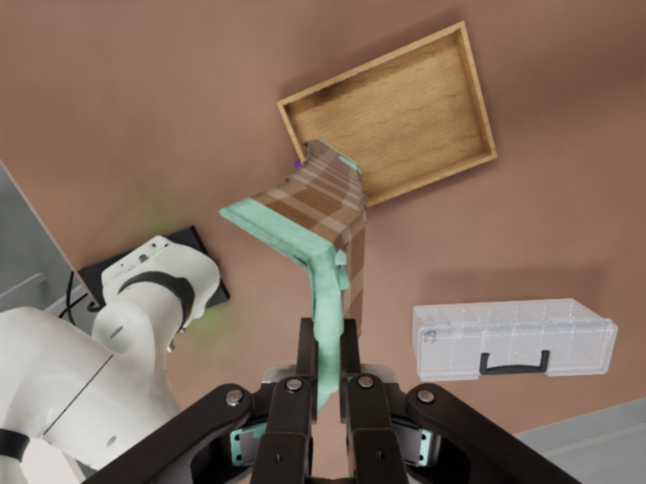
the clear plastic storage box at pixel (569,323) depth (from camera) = 697mm
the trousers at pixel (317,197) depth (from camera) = 233mm
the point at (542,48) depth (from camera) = 641mm
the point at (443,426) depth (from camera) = 104mm
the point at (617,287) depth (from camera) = 790mm
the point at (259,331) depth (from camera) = 830mm
